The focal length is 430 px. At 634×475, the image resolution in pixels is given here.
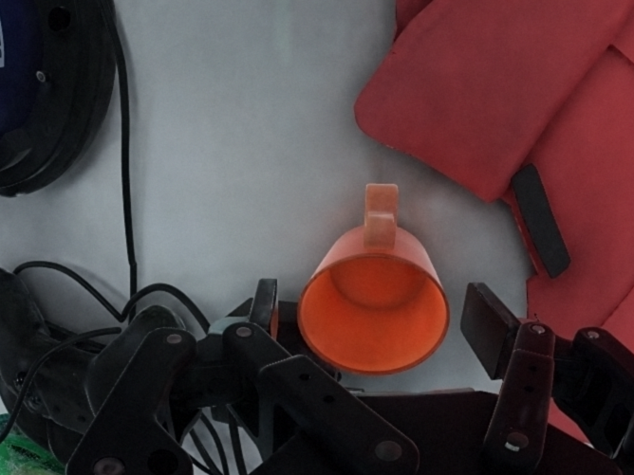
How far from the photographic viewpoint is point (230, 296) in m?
0.217

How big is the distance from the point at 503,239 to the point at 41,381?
10.75 inches

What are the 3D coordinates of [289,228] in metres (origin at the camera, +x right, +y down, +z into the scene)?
(-0.013, -0.004, 0.194)

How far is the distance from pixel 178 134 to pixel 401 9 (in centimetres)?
10.9

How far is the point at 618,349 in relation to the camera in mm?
104

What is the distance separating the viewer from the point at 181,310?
0.747 feet

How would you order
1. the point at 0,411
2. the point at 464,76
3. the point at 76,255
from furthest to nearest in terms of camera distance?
1. the point at 0,411
2. the point at 76,255
3. the point at 464,76

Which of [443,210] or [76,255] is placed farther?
[76,255]

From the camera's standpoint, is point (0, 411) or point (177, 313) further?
point (0, 411)

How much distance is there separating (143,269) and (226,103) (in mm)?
104

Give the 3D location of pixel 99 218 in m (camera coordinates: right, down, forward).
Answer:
(-0.116, -0.009, 0.210)

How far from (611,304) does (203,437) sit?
0.887ft

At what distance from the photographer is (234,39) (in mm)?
159

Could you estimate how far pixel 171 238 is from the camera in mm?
207

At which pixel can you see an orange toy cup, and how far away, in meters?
[371, 322], 0.197 meters

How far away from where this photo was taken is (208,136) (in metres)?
0.180

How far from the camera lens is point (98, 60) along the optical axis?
0.160 m

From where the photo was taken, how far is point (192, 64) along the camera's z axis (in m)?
0.167
